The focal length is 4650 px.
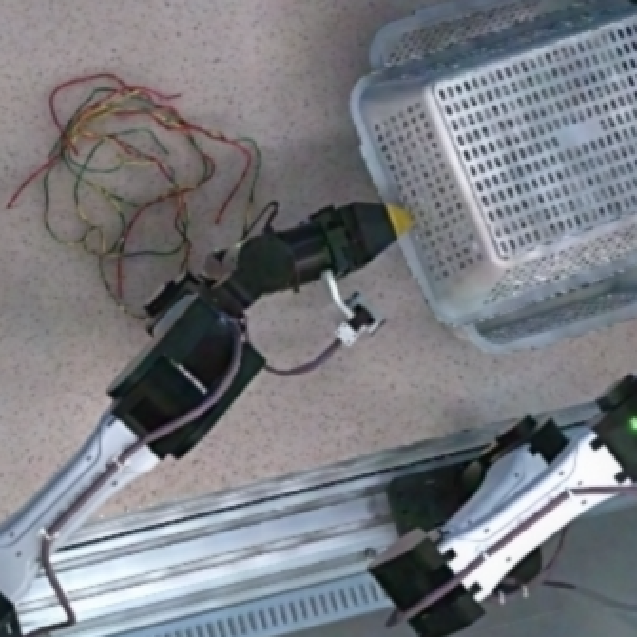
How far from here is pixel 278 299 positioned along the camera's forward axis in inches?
180.95

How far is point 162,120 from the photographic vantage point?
4590 millimetres

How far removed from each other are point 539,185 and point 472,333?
16.5cm

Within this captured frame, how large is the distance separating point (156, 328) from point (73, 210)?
189 millimetres

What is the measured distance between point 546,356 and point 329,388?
0.794ft

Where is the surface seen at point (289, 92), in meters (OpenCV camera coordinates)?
(-0.029, -0.227, 4.650)

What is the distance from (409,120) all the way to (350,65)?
0.203 meters

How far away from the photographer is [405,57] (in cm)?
467.2

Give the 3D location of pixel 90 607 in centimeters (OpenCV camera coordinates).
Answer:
(-21.8, 27.6, 445.3)

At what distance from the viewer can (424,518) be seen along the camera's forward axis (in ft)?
15.033

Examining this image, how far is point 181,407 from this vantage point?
419.5 cm

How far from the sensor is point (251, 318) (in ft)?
15.029

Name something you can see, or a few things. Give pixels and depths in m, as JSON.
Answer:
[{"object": "white basket", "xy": [379, 96], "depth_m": 4.529}]

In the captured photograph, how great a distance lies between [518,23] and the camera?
4637mm

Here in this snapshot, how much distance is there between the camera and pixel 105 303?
4525mm
